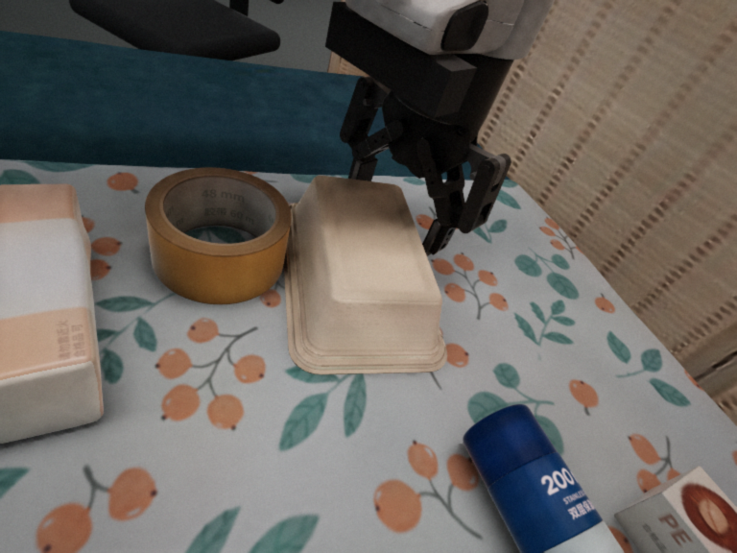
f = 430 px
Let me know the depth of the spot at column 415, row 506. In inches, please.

approximately 9.8 inches

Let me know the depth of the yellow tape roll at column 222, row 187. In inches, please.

approximately 13.4 inches

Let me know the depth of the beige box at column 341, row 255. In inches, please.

approximately 12.0 inches

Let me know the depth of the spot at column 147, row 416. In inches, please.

approximately 9.6 inches

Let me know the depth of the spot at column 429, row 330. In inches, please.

approximately 12.1 inches

